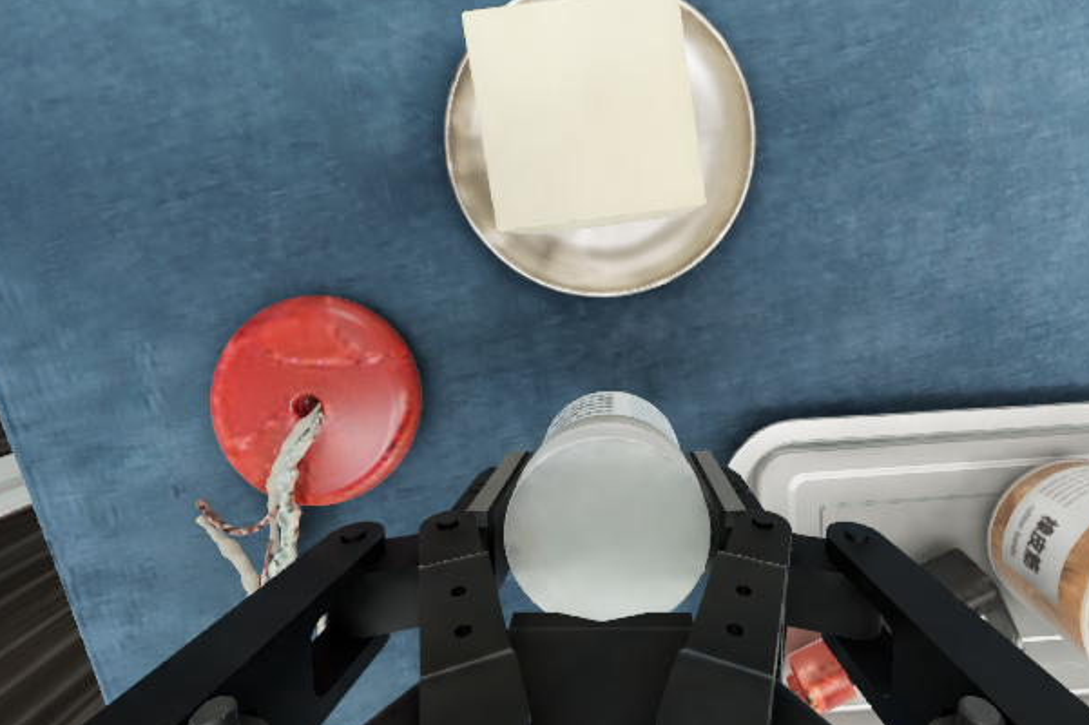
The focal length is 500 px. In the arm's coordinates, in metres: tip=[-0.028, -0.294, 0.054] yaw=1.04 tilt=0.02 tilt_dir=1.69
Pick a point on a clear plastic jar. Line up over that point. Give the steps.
Clear plastic jar: pixel (1069, 531)
Spot straight below the gripper: (610, 456)
Offset right in the picture ≈ 0.196 m
Offset up in the picture ≈ -0.048 m
Picture right, in the arm's axes = (cos(yaw), sin(yaw)) = (cos(1.04), sin(1.04)) = (0.506, 0.862)
Picture up, in the arm's axes = (-sin(yaw), cos(yaw)) = (-0.862, 0.506)
Move = offset right × picture right + offset up × picture up = 0.196 × (0.506, 0.862) + (-0.048) × (-0.862, 0.506) = (0.141, 0.145) m
Goal = tip + move = (-0.028, -0.294) + (0.141, 0.145) = (0.113, -0.149) m
Distance to move = √(0.141² + 0.145²) = 0.202 m
Already lined up (within 0.02 m)? 0.202 ≥ 0.02, so no
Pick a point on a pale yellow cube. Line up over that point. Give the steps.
Pale yellow cube: pixel (626, 140)
Spot straight below the gripper: (610, 456)
Offset right in the picture ≈ 0.005 m
Offset up in the picture ≈ 0.107 m
Picture right, in the arm's axes = (cos(yaw), sin(yaw)) = (cos(1.04), sin(1.04)) = (0.506, 0.862)
Picture up, in the arm's axes = (-sin(yaw), cos(yaw)) = (-0.862, 0.506)
Move = offset right × picture right + offset up × picture up = 0.005 × (0.506, 0.862) + 0.107 × (-0.862, 0.506) = (-0.090, 0.058) m
Goal = tip + move = (-0.028, -0.294) + (-0.090, 0.058) = (-0.118, -0.236) m
Distance to move = √((-0.090)² + 0.058²) = 0.107 m
Already lined up (within 0.02 m)? 0.107 ≥ 0.02, so no
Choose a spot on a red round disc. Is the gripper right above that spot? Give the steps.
Red round disc: pixel (305, 372)
Spot straight below the gripper: (610, 456)
Offset right in the picture ≈ -0.138 m
Offset up in the picture ≈ 0.016 m
Picture right, in the arm's axes = (cos(yaw), sin(yaw)) = (cos(1.04), sin(1.04)) = (0.506, 0.862)
Picture up, in the arm's axes = (-sin(yaw), cos(yaw)) = (-0.862, 0.506)
Move = offset right × picture right + offset up × picture up = -0.138 × (0.506, 0.862) + 0.016 × (-0.862, 0.506) = (-0.084, -0.111) m
Goal = tip + move = (-0.028, -0.294) + (-0.084, -0.111) = (-0.112, -0.405) m
Distance to move = √((-0.084)² + (-0.111)²) = 0.139 m
Lined up (within 0.02 m)? 0.139 ≥ 0.02, so no
